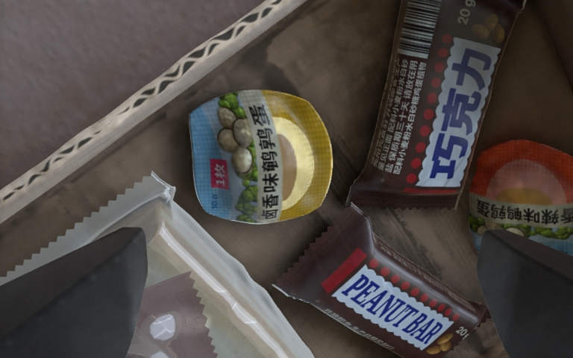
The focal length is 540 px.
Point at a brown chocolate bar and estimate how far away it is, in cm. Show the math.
Pixel: (443, 101)
Opposite edges: (384, 89), (484, 116)
Size in pixels = √((484 - 384)² + (116 - 89)²) = 104 px
Actual size ≈ 3.2 cm
Distance from the camera = focal length × actual size / size in pixels = 540 × 3.2 / 104 = 16.6 cm
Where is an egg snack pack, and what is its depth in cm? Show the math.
Pixel: (254, 145)
Opposite edges: (192, 162), (331, 150)
Size in pixels = √((331 - 192)² + (162 - 150)²) = 140 px
Actual size ≈ 4.4 cm
Distance from the camera = focal length × actual size / size in pixels = 540 × 4.4 / 140 = 17.0 cm
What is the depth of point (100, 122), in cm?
11.1
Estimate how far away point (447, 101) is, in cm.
16.4
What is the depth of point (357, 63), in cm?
17.2
